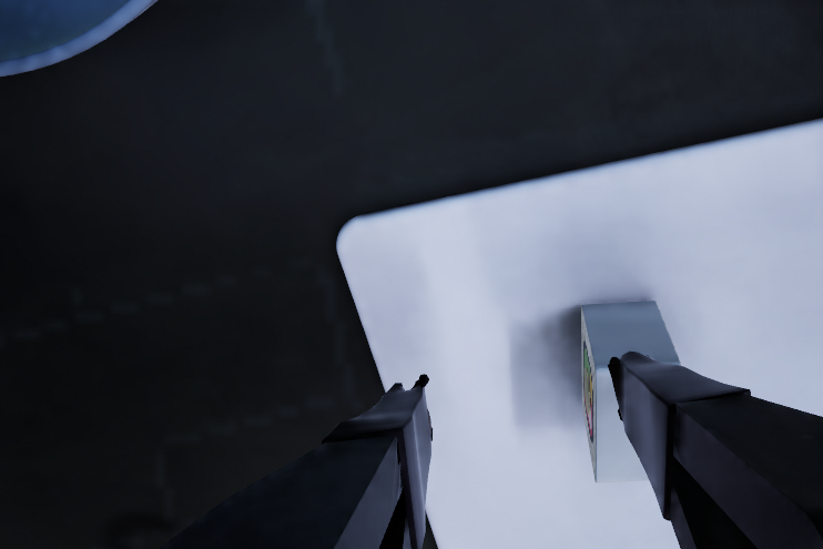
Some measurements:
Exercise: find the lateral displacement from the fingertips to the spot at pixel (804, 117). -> Around 8.3cm to the right.
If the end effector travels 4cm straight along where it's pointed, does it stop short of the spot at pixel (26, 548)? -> Yes
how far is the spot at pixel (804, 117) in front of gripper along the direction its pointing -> I'd say 8.4cm.
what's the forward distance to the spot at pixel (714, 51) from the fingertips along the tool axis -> The spot at pixel (714, 51): 8.6cm.
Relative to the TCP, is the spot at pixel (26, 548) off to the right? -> No
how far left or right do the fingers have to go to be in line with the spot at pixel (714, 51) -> Close to 5.7cm to the right.
